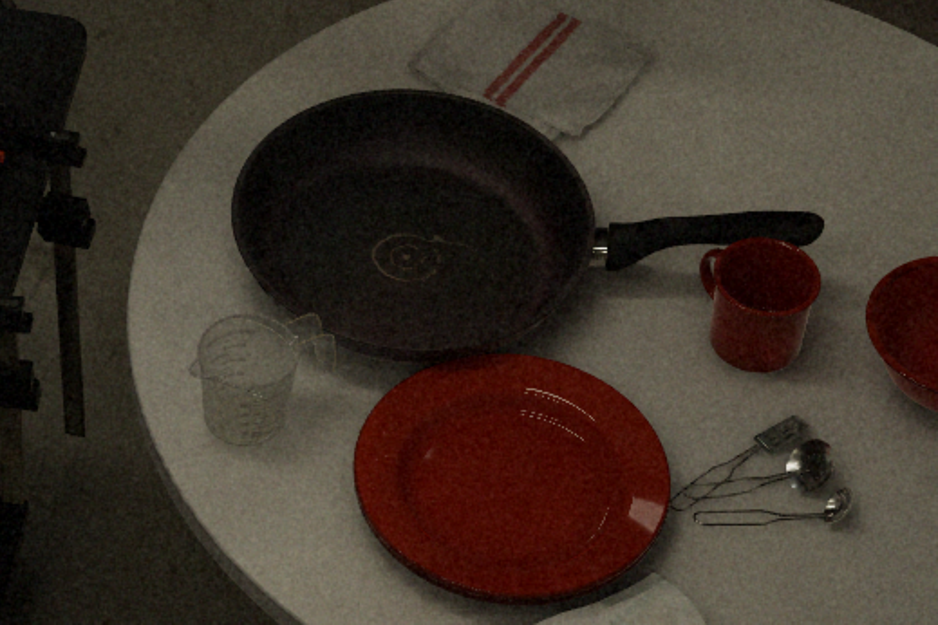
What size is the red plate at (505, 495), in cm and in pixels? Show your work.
Real size ≈ 25.7 cm
Opposite edges: (354, 475), (670, 475)
Size in the image = 670 - 354 = 316 px
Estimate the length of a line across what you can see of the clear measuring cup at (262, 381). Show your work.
Real size ≈ 10.5 cm
Opposite edges: (262, 316), (262, 443)
Size in the image = 443 - 316 = 127 px
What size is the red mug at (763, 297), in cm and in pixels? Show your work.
Real size ≈ 11.6 cm
Opposite edges: (754, 236), (774, 372)
Size in the image = sqrt((774 - 754)^2 + (372 - 236)^2) = 137 px
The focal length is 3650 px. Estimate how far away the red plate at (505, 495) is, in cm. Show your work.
Distance from the camera = focal length * real size / size in the image = 3650 * 25.7 / 316 = 296.9 cm
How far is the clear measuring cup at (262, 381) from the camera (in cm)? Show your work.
Distance from the camera = focal length * real size / size in the image = 3650 * 10.5 / 127 = 301.8 cm
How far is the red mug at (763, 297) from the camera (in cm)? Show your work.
Distance from the camera = focal length * real size / size in the image = 3650 * 11.6 / 137 = 309.1 cm
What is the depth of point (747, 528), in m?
2.981
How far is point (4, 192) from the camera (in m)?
3.129
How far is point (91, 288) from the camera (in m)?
4.132
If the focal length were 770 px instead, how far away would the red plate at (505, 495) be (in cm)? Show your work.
Distance from the camera = focal length * real size / size in the image = 770 * 25.7 / 316 = 62.6 cm
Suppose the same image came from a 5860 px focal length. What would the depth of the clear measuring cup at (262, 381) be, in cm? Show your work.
Distance from the camera = focal length * real size / size in the image = 5860 * 10.5 / 127 = 484.5 cm
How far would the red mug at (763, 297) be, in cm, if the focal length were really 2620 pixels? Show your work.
Distance from the camera = focal length * real size / size in the image = 2620 * 11.6 / 137 = 221.8 cm
